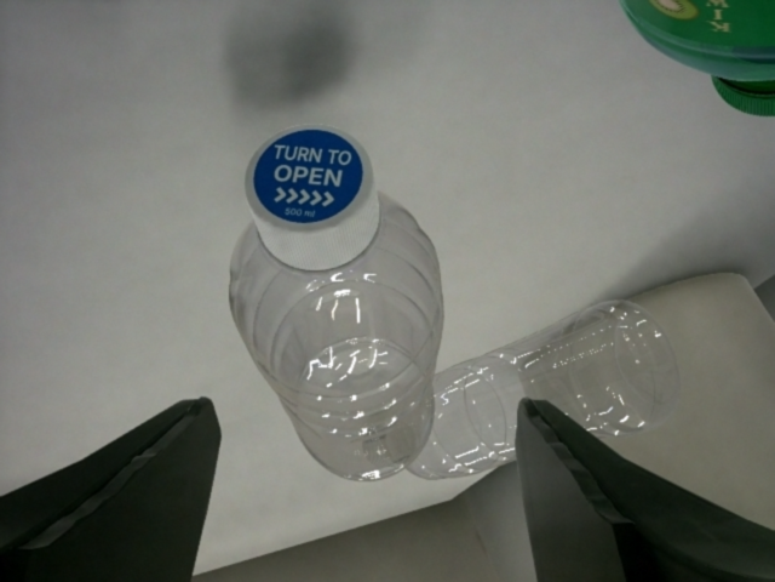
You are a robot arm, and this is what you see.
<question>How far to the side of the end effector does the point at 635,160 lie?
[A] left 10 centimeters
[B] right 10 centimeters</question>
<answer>B</answer>
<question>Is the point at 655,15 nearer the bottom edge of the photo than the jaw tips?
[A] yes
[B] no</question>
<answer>B</answer>
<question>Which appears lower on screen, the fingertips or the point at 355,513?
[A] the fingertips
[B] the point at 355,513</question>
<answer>B</answer>
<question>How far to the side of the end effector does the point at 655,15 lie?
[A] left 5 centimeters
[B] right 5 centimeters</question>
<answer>B</answer>
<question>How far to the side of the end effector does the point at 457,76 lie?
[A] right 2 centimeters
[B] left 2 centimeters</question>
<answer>A</answer>
